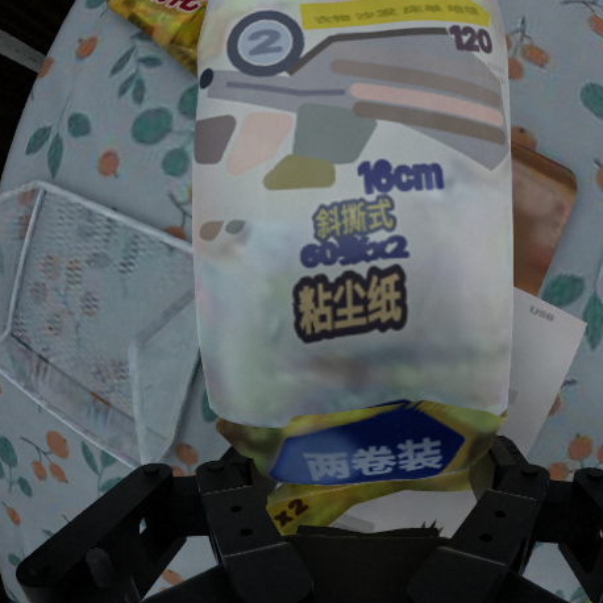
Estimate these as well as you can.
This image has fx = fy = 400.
<question>how far should the hand go to the side and up or down to be in front of the basket at <28, 260>
Use centimeters.</question>
<answer>29.5 cm left, then 8.7 cm up</answer>
<question>What is the remaining forward travel for the fingers to reach the basket at <28, 260>? Use centimeters.</question>
<answer>About 10.8 cm</answer>
